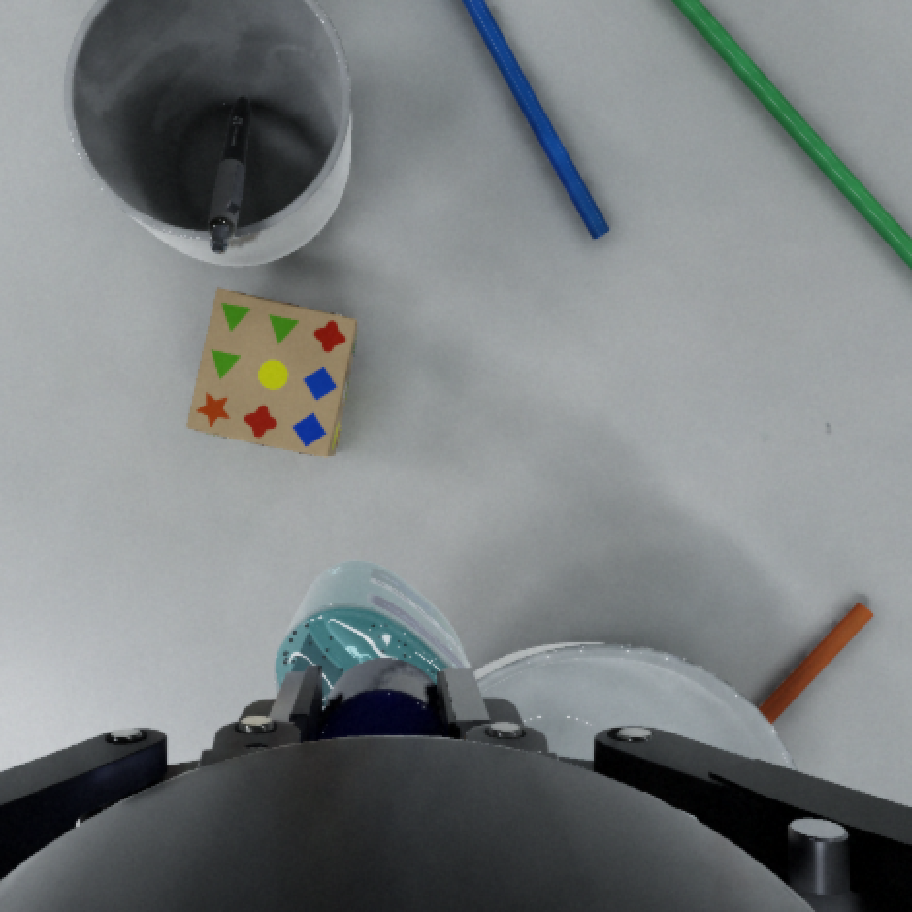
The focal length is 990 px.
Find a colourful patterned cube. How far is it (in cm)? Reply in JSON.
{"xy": [251, 356], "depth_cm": 36.2}
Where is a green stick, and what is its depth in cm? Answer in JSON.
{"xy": [848, 191], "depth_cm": 41.3}
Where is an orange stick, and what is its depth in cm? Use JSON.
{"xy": [800, 678], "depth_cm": 41.5}
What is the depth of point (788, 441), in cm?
42.1
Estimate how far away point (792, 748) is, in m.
0.423
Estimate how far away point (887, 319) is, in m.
0.421
